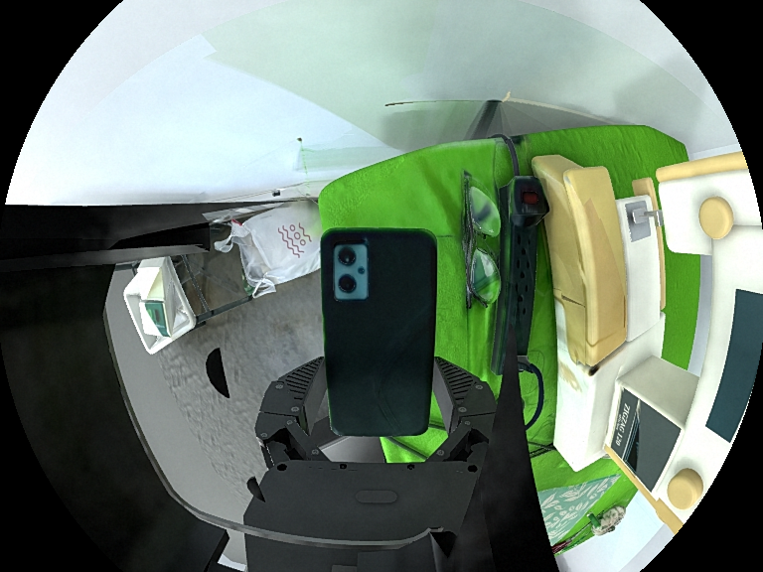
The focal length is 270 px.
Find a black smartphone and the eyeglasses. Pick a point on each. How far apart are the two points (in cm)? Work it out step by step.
Black smartphone: at (398, 341), depth ≈ 19.4 cm
Eyeglasses: at (487, 270), depth ≈ 28.0 cm
Difference in the image plane ≈ 12.0 cm
Depth difference = 28.0 − 19.4 = 8.6 cm
Distance = √(difference in the image plane² + depth difference²) = √(12.0² + 8.6²) = 14.8 cm
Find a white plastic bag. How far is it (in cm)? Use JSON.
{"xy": [261, 244], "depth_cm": 86.1}
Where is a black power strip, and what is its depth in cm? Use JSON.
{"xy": [522, 195], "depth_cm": 24.8}
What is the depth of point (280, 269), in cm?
89.8
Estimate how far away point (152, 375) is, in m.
1.147
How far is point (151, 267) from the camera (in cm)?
59.1
